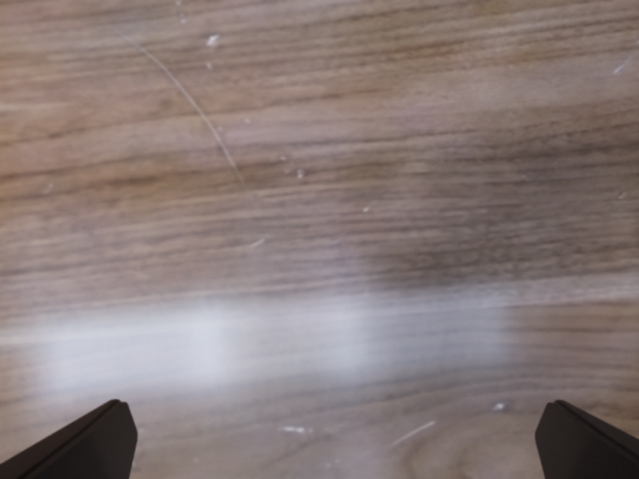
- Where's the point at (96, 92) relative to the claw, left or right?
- Left
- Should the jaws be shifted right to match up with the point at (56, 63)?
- No
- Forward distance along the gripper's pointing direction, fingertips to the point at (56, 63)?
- 21.4 cm
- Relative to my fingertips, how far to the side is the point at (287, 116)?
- Left by 1.8 cm
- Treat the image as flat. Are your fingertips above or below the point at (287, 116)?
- Below
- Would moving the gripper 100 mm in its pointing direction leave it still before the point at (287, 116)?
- Yes
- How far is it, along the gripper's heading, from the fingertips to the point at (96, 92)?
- 20.4 cm
